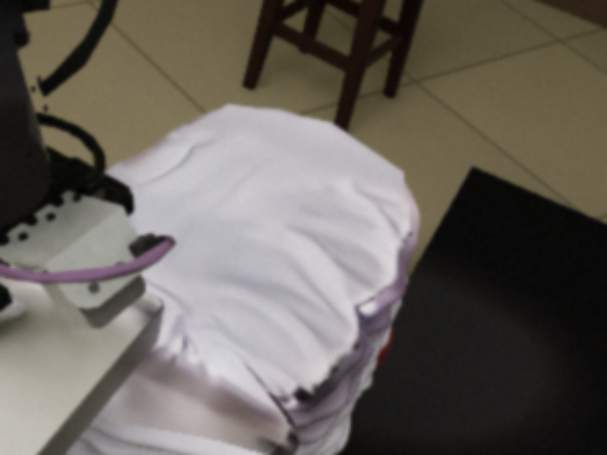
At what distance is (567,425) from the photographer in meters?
1.740

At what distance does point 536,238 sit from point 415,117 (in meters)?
0.464

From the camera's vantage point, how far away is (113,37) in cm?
240.4

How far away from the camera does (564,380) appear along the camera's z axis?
6.000ft

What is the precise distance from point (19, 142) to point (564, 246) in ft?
6.104

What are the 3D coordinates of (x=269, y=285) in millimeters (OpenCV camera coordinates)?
(-29, 50, 829)

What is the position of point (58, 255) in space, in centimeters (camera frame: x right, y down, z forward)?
(-12.4, 1.4, 49.3)

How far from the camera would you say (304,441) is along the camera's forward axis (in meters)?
0.814

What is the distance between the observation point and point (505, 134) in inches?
96.84

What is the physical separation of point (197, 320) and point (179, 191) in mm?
164

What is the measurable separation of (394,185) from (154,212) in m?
0.259

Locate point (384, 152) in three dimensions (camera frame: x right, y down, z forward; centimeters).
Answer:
(18.5, -16.9, 228.3)

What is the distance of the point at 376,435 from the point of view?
1624mm

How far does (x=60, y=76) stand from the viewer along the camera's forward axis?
0.461 meters

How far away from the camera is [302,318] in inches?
32.23

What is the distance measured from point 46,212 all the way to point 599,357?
1559mm

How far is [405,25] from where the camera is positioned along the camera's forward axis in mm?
2341

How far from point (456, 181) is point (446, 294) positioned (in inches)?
15.67
